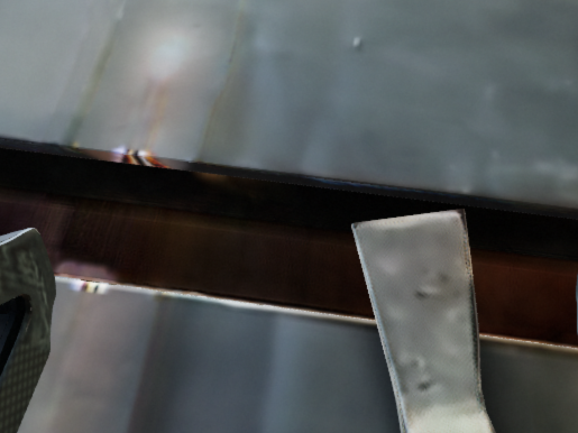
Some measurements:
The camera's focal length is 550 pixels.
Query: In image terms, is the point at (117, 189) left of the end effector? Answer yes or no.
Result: yes
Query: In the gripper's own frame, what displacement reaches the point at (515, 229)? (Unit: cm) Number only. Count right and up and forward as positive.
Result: (13.9, -17.0, 26.4)
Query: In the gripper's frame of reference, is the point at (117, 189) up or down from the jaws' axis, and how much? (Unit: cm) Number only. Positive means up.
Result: -16.3
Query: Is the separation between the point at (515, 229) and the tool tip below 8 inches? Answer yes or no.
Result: no
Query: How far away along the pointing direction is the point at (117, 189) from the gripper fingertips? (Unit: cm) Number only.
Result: 31.3
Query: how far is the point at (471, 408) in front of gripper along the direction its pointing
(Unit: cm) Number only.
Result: 4.1
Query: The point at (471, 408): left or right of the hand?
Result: right
